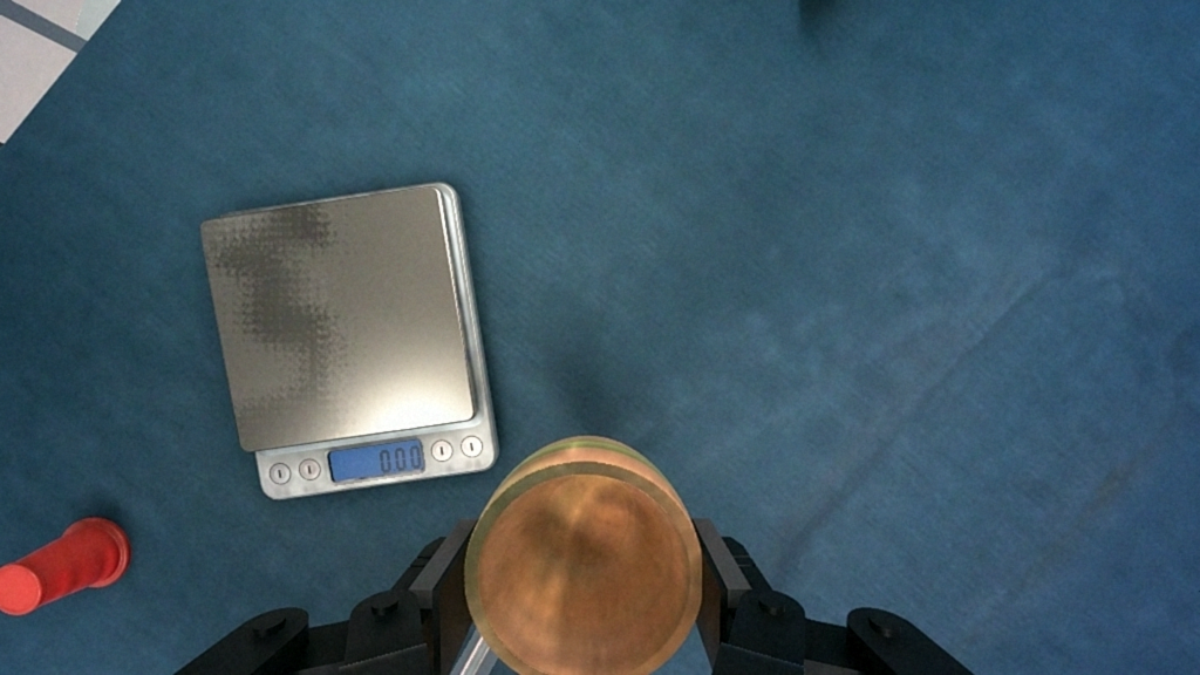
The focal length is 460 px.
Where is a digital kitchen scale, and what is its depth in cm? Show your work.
Pixel: (334, 301)
Opposite edges: (327, 198), (372, 486)
Span in pixels = sqrt((372 - 327)**2 + (486 - 198)**2) = 291 px
Actual span ~ 12.2 cm
Distance = focal length * actual span / span in pixels = 460 * 12.2 / 291 = 19.3 cm
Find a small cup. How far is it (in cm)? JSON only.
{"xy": [552, 565], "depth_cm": 14.4}
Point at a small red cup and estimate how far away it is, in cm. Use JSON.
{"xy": [104, 553], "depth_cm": 20.3}
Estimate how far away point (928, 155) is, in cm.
20.1
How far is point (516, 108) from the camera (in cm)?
20.1
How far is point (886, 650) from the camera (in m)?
0.077
